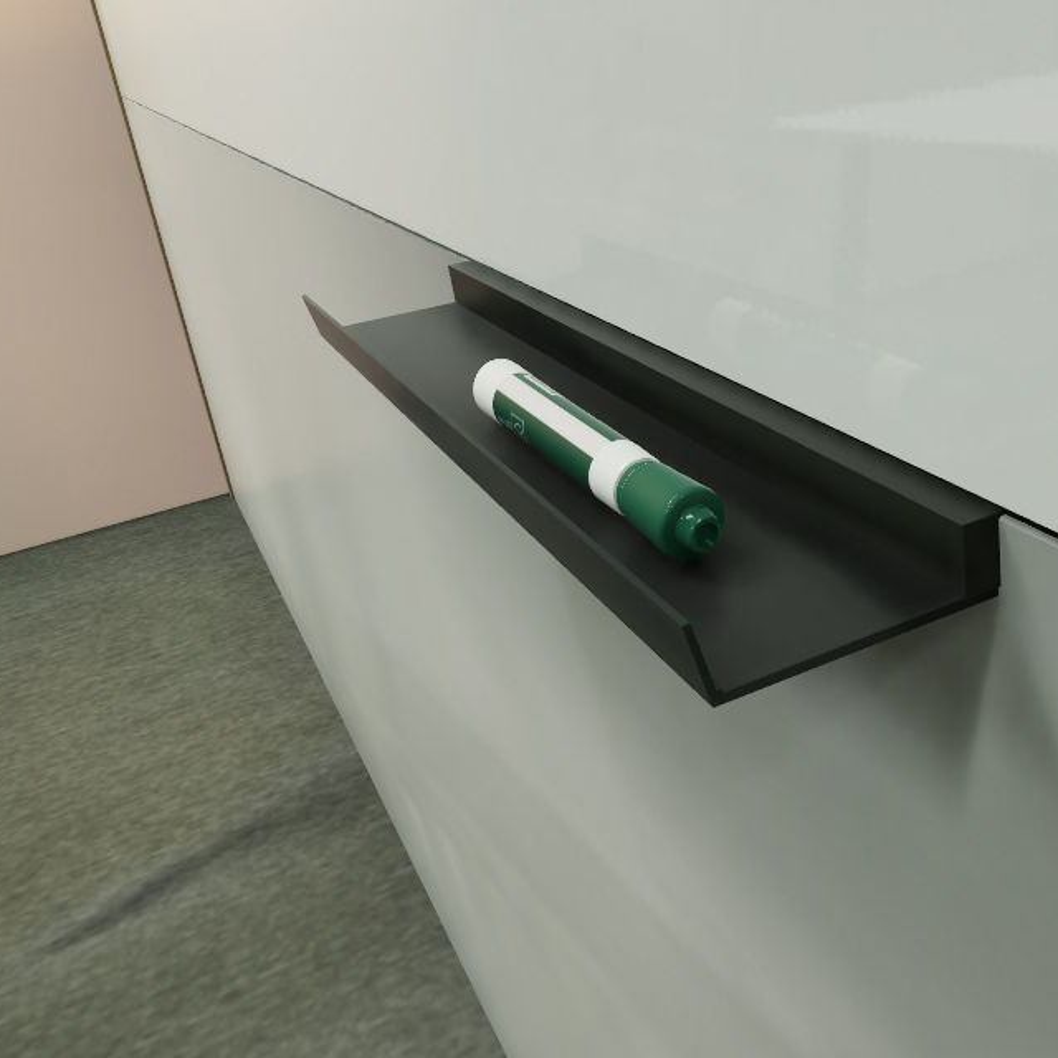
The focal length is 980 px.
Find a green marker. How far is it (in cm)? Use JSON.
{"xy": [693, 526], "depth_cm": 22.5}
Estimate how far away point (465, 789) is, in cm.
83.8
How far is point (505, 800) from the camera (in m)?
0.716
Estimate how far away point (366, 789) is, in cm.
144.9
